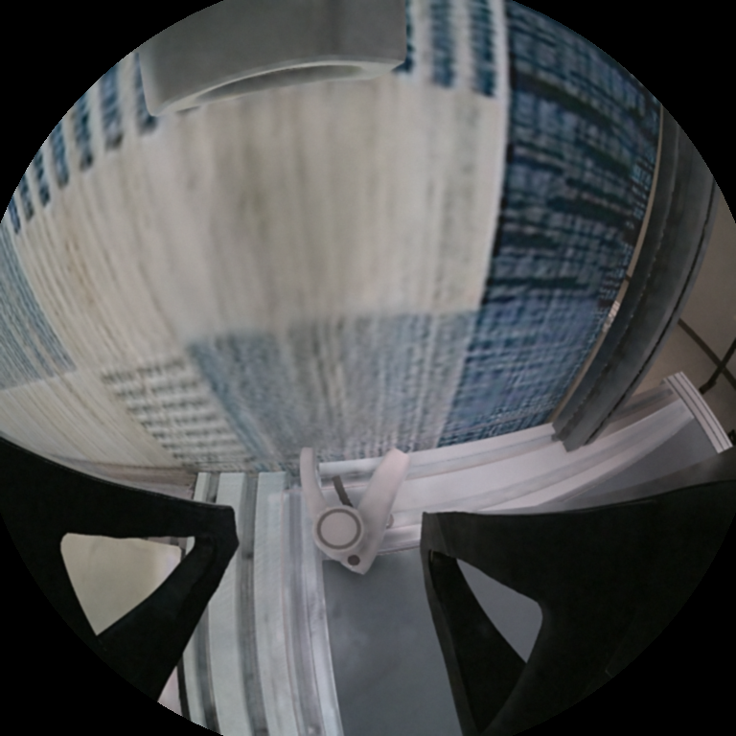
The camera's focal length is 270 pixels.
[request] Camera distance of point (202, 591), in mm? Don't use digits.
[reply] forty-two millimetres
[request] Checking: how far is the off-white v-shaped gadget at (331, 529) from my camera right now, in mm? Don't use digits.
[reply] one hundred eight millimetres
[request] Is point (389, 560) further back in the scene than point (287, 472)? Write 1 for yes and 0 for no.
[reply] 0
[request] Depth-wise, point (236, 482) or point (274, 642): which comes first?
[reply] point (274, 642)
[request] Could you tell me how far apart point (202, 591) and the off-white v-shaped gadget at (331, 529) really are, in mm? Don't use digits.
[reply] seventy-two millimetres
